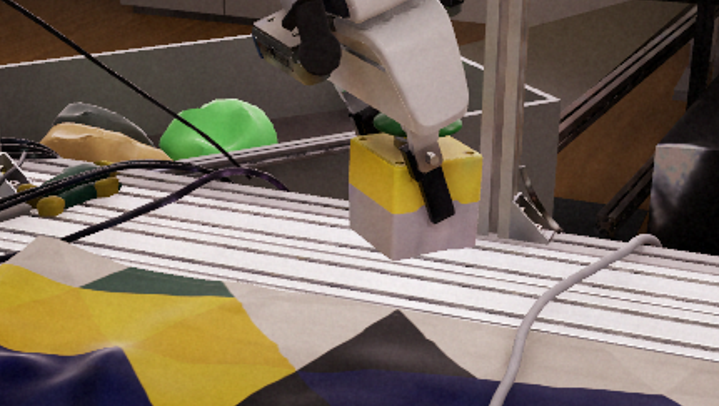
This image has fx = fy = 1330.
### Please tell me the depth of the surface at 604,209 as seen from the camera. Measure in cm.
272 centimeters

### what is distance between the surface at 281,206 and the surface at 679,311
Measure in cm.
38 centimeters

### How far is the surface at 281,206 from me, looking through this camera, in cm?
122 centimeters

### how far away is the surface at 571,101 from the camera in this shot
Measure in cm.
266 centimeters

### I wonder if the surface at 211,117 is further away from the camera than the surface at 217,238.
yes

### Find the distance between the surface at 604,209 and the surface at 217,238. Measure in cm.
169 centimeters

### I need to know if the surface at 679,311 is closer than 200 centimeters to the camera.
yes

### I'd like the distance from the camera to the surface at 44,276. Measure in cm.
103 centimeters

